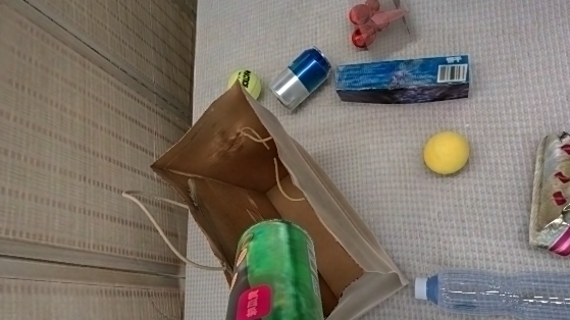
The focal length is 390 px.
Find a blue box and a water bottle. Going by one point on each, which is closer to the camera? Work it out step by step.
Blue box: pixel (427, 84), depth ≈ 60.1 cm
Water bottle: pixel (566, 299), depth ≈ 46.5 cm
Depths: 46.5 < 60.1
Closer to the camera: water bottle
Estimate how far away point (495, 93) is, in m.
0.61
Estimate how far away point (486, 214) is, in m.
0.57
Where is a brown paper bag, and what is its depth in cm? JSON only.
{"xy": [237, 174], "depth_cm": 62.5}
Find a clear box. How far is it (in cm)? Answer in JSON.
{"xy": [386, 31], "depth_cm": 63.1}
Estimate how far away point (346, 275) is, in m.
0.64
